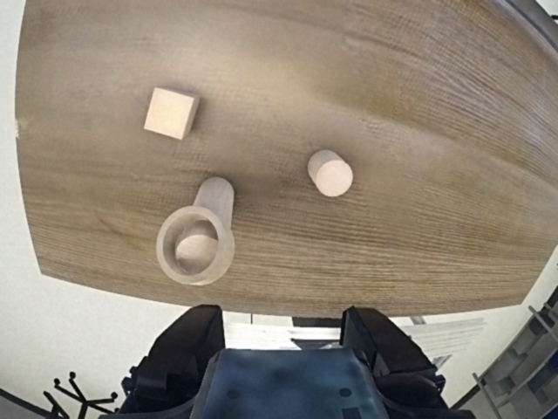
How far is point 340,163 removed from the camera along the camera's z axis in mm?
198

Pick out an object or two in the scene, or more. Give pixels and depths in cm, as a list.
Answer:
- short light wooden cylinder (335, 171): 20.1 cm
- light wooden ring (224, 233): 13.7 cm
- light wooden cube (177, 110): 17.1 cm

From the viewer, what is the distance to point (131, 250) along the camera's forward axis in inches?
9.68

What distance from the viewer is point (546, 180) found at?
0.876ft

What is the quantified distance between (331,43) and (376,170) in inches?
4.52

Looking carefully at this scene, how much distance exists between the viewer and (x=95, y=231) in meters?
0.23

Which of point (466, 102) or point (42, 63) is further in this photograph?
point (466, 102)

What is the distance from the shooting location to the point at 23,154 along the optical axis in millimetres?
188

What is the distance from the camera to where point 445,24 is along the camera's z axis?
7.07 inches

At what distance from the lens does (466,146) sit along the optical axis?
23.4 cm

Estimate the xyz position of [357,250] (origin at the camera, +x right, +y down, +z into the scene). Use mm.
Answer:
(79, 41, 273)

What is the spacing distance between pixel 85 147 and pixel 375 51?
0.25 meters

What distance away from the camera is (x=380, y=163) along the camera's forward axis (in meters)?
0.23

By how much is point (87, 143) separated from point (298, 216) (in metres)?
0.20

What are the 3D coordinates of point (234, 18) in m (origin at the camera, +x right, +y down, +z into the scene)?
(-0.032, -0.139, 0.171)

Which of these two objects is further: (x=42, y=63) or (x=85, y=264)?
(x=85, y=264)

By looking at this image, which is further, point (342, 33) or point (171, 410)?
point (342, 33)

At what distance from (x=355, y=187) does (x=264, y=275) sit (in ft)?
0.40
